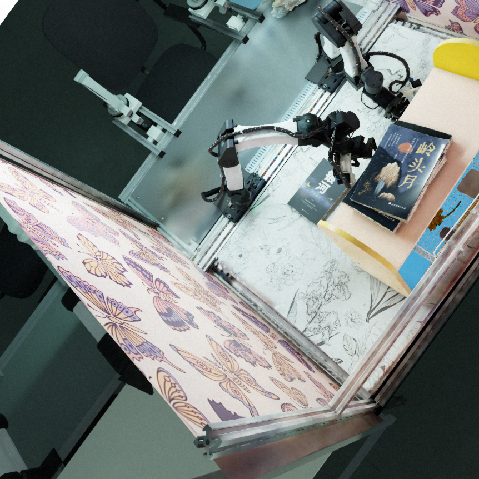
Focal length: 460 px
* **longest side of the dark blue book near (407, 161) (centimetres):** 21
* **the dark blue book near (407, 161) measured width (centimetres):** 15
